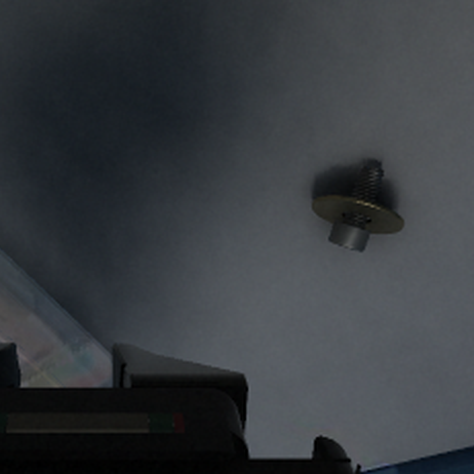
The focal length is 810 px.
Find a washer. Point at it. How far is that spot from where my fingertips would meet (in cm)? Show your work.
Where the fingertips would meet: at (66, 366), depth ≈ 21.9 cm
Washer: at (380, 214), depth ≈ 27.3 cm
Ahead = object depth - fingertip depth = 27.3 - 21.9 = 5.4 cm
Right of the fingertips ≈ 10.3 cm
Down from the fingertips ≈ -4.7 cm
Total distance = sqrt(ahead^2 + right^2 + down^2) = sqrt(5.4^2 + 10.3^2 + (-4.7)^2) = 12.5 cm
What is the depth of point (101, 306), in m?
0.338
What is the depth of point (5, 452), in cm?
12.0
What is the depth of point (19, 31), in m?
0.268
